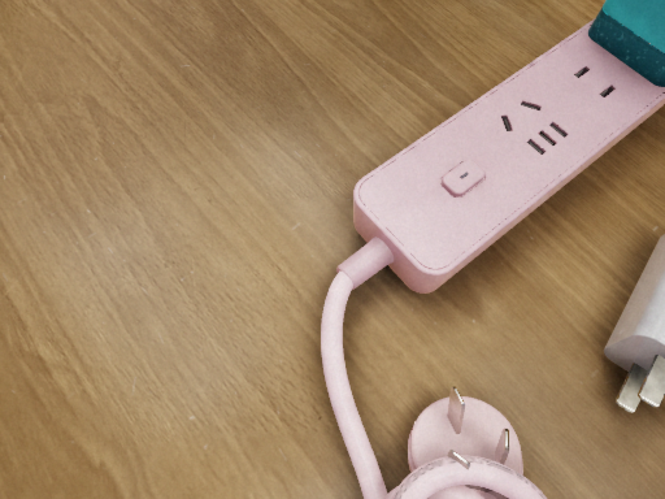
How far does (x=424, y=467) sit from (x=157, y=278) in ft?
0.378

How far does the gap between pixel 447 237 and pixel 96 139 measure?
0.153m

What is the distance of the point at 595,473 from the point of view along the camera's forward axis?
0.525 feet

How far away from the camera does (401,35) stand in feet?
0.792

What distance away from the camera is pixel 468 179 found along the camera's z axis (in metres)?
0.174

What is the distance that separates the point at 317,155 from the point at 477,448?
128 millimetres

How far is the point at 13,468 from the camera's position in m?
0.158

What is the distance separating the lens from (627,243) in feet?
0.641

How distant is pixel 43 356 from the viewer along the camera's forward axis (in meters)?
0.173

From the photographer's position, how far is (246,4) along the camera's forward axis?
0.816ft

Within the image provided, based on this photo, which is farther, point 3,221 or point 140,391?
point 3,221

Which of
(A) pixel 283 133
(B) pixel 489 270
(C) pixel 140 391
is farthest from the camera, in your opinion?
(A) pixel 283 133

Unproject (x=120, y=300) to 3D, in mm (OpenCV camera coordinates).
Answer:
(-78, 19, 182)

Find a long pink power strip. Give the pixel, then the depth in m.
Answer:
[561, 120], 0.188 m

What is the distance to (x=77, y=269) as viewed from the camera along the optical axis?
187 millimetres

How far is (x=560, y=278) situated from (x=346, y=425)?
100 mm

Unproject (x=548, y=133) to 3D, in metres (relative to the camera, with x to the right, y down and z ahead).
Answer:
(0.081, -0.044, 0.185)
